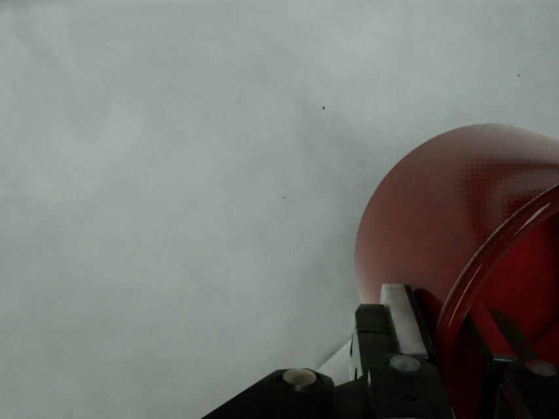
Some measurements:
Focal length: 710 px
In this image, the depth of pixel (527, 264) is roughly 22.5 cm.
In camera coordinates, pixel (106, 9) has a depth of 27.7 cm.
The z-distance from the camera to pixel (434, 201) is 17.4 cm.
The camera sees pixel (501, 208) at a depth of 14.8 cm.
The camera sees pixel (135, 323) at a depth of 30.9 cm.
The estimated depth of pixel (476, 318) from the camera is 14.2 cm.
